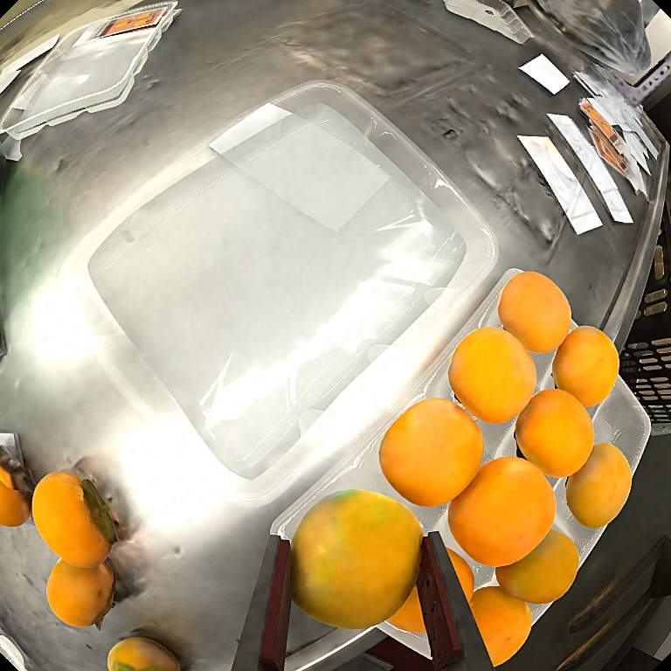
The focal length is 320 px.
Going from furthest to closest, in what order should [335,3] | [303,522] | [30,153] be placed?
[335,3]
[30,153]
[303,522]

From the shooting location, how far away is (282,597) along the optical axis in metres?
0.07

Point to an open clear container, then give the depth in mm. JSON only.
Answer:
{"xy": [316, 210], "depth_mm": 176}

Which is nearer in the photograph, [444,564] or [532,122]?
[444,564]

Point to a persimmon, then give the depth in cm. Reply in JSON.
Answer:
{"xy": [338, 543], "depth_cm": 8.0}

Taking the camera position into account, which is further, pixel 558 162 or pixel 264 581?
pixel 558 162

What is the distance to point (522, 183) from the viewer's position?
227 millimetres

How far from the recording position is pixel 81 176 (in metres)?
0.17

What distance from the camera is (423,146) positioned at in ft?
0.70

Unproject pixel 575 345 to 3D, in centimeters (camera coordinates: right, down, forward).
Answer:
(13.9, 0.6, 14.8)

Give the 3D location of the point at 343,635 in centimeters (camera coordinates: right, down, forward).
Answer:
(0.5, 18.6, 13.5)

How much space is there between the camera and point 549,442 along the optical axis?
0.13 metres

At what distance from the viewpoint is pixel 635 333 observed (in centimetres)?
39.3

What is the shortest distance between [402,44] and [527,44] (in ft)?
1.11

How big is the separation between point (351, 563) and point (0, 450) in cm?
22.5

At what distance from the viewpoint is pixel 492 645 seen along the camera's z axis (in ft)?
0.29

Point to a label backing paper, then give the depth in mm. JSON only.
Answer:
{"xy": [548, 79], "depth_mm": 285}

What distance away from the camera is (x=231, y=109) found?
196mm

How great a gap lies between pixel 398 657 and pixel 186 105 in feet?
4.01

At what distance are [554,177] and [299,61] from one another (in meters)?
0.27
